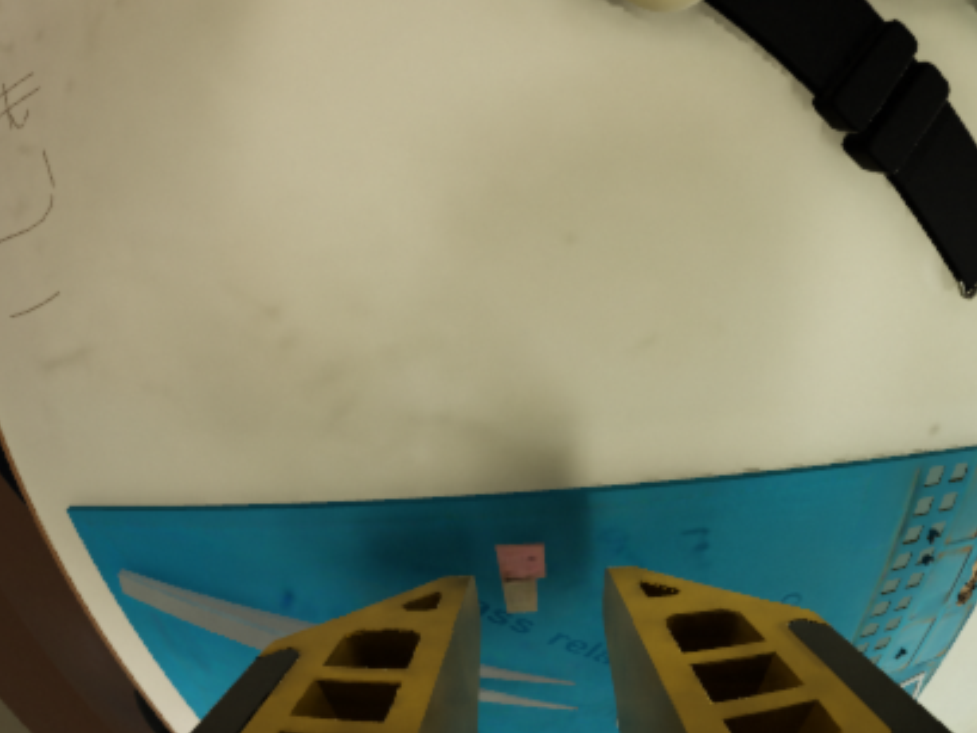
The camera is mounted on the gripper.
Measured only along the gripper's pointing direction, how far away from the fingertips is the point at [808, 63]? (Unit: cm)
1.1 cm
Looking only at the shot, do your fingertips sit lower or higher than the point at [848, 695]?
Higher
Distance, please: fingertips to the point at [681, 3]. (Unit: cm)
9.6 cm
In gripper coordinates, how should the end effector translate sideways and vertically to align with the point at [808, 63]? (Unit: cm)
Right: 4.0 cm; up: 8.9 cm
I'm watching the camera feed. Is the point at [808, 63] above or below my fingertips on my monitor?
Above
